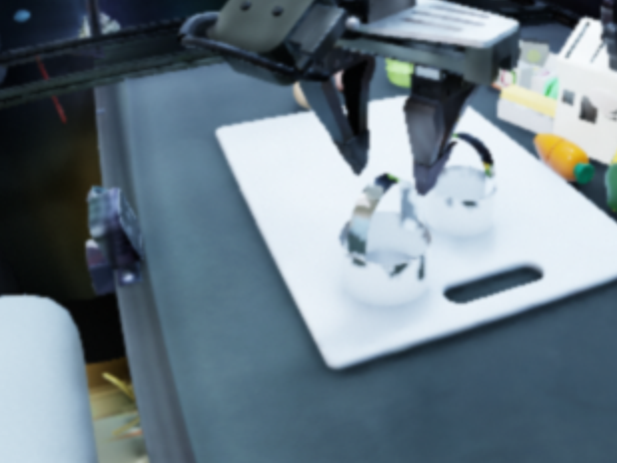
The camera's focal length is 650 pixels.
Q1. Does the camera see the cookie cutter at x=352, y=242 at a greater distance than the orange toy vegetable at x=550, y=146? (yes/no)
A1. no

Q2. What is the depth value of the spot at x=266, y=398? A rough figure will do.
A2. around 0.38m

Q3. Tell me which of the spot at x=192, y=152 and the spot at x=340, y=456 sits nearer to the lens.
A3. the spot at x=340, y=456

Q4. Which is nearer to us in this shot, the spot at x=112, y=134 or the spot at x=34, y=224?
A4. the spot at x=112, y=134

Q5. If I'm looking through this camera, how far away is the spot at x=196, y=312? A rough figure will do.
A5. around 0.45m

